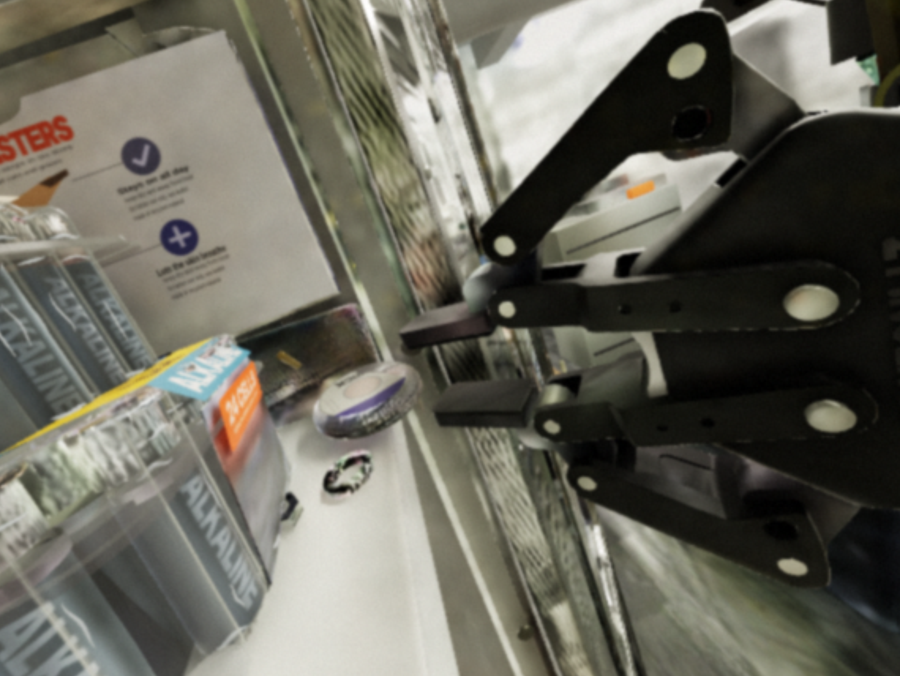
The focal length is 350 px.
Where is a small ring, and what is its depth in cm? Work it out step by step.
Location: (341, 490)
Edge pixels: (326, 496), (370, 452)
Size in the image = sqrt((370 - 326)^2 + (496 - 452)^2) = 62 px
True size ≈ 1.7 cm
Depth = focal length * true size / size in the image = 350 * 1.7 / 62 = 9.6 cm
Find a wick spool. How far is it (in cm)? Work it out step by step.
Location: (387, 383)
Edge pixels: (315, 426), (418, 374)
Size in the image = sqrt((418 - 315)^2 + (426 - 374)^2) = 115 px
True size ≈ 4.2 cm
Depth = focal length * true size / size in the image = 350 * 4.2 / 115 = 12.8 cm
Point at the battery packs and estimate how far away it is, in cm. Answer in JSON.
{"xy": [63, 659], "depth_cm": 4.9}
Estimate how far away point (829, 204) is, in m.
0.061
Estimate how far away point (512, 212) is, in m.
0.089
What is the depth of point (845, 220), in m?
0.061
